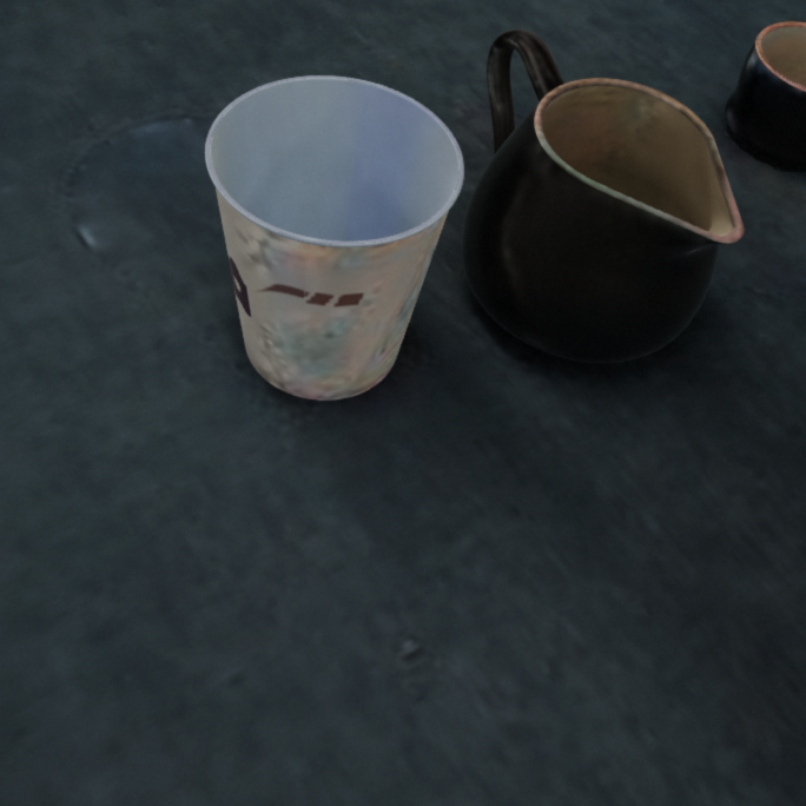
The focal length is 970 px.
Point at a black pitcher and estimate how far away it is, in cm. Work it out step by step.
Location: (541, 252)
Endpoints: (525, 341), (643, 84)
Apparent span = sqrt((643 - 525)**2 + (341 - 84)**2) = 283 px
Actual span ~ 9.6 cm
Depth = focal length * actual span / apparent span = 970 * 9.6 / 283 = 32.9 cm
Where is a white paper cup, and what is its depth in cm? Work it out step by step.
Location: (297, 187)
Endpoints: (316, 75), (381, 380)
Apparent span = sqrt((381 - 316)**2 + (380 - 75)**2) = 312 px
Actual span ~ 9.8 cm
Depth = focal length * actual span / apparent span = 970 * 9.8 / 312 = 30.5 cm
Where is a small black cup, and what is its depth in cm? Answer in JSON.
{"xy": [793, 106], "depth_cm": 40.8}
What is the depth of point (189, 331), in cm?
32.8
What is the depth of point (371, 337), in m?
0.29
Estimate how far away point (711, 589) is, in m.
0.29
